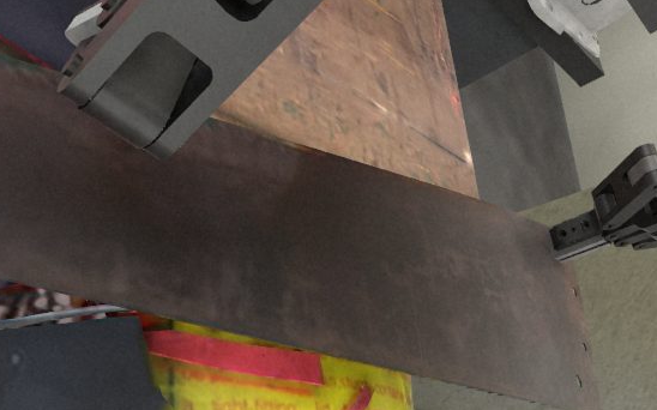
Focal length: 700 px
Judging from the image, how far is point column 158, row 192 from the pink strip scrap at pixel column 254, row 359? I need it in cm. Reply in plain English.
The segment joining point column 158, row 192 and the pink strip scrap at pixel column 254, row 359 has a length of 8.8 centimetres.
Could you check if the pink strip scrap at pixel column 254, row 359 is closer to the camera than 50 centimetres?
yes
Could you tell me how far apart point column 469, row 79 and point column 95, row 242 really are? I need it in cm. Reply in plain English.
Point column 95, row 242 lies at a distance from point column 469, row 79 of about 57.6 centimetres.
i need the depth for point column 469, row 79
I need it in cm. Reply in plain English.
From the lens, point column 469, row 79 is about 69.5 centimetres away.
